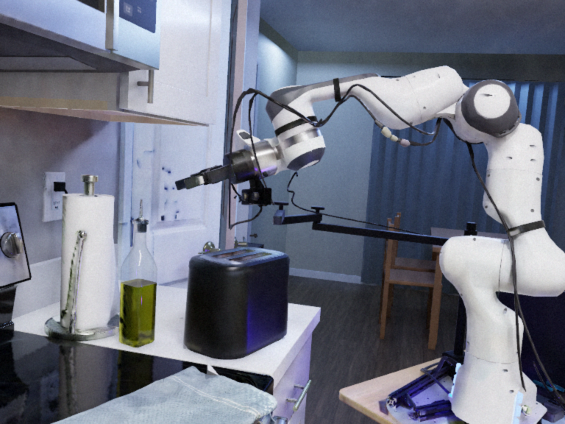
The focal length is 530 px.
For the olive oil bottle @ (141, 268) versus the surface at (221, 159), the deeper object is the surface at (221, 159).
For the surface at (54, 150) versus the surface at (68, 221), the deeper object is the surface at (54, 150).
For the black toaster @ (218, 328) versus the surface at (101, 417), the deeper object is the black toaster @ (218, 328).
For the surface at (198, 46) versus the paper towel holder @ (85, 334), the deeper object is the surface at (198, 46).
